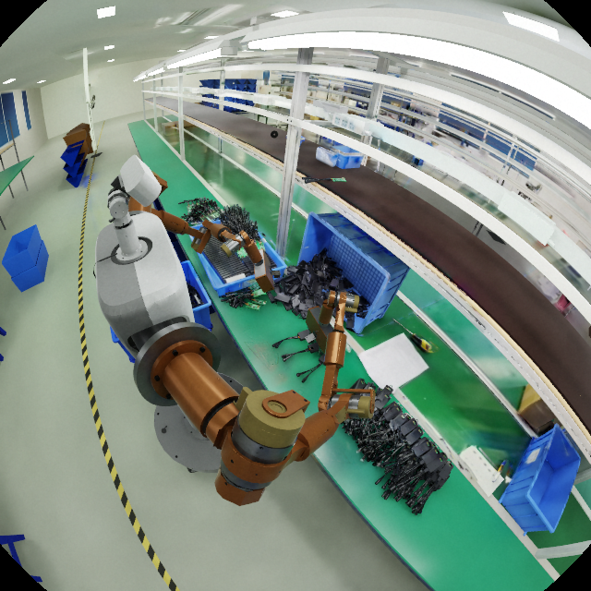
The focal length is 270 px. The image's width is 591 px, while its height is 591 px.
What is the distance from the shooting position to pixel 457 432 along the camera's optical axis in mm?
847

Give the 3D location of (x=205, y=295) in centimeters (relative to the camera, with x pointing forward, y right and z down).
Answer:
(116.2, -40.9, 0.2)

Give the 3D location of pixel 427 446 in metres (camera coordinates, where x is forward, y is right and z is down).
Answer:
(0.713, 0.439, 0.503)

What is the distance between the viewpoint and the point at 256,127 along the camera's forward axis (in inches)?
62.85

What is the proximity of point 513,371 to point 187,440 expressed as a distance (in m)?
1.736

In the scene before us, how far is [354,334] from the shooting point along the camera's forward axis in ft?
3.766

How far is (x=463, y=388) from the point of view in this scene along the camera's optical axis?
995 mm

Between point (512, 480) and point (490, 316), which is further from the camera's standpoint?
point (512, 480)

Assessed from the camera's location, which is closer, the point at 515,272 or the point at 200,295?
the point at 515,272

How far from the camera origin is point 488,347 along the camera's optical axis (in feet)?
3.832

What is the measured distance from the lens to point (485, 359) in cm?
111.1

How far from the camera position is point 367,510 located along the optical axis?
0.643m

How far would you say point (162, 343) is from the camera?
0.358 m

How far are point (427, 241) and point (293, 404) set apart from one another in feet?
2.257

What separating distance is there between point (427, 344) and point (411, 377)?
19.1 cm

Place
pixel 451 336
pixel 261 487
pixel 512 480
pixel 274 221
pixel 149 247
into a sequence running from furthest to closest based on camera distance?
1. pixel 274 221
2. pixel 451 336
3. pixel 512 480
4. pixel 149 247
5. pixel 261 487

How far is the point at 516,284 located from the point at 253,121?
2048 mm
